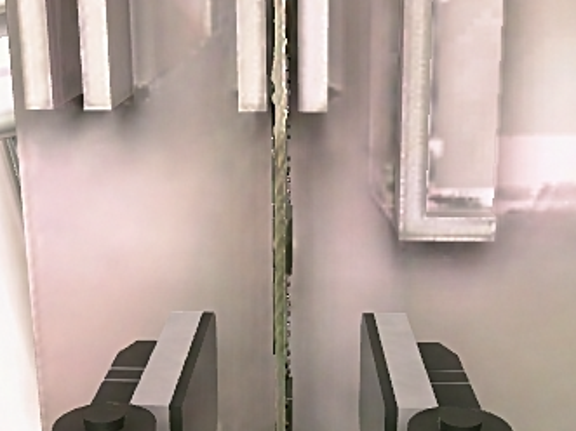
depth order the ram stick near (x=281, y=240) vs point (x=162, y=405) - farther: The ram stick near (x=281, y=240)
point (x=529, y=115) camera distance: 18.5 centimetres
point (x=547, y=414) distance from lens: 20.1 centimetres
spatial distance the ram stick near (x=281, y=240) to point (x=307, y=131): 3.3 centimetres
